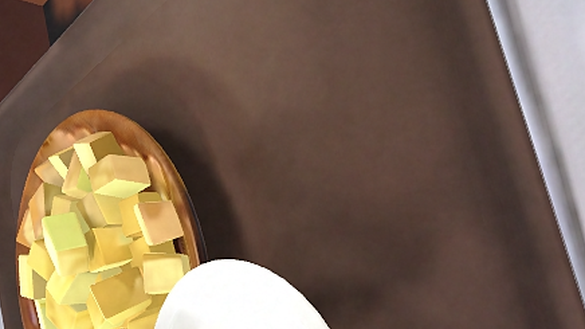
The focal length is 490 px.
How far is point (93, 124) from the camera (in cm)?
26.8
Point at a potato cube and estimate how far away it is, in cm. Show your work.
Position in the image: (120, 175)
Opposite edges: (88, 173), (150, 179)
Apparent size = √((150 - 88)² + (179 - 173)²) = 62 px
Physical size ≈ 3.0 cm
Distance from the camera = focal length × physical size / apparent size = 490 × 3.0 / 62 = 23.7 cm
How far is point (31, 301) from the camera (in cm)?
33.1
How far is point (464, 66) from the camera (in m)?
0.164
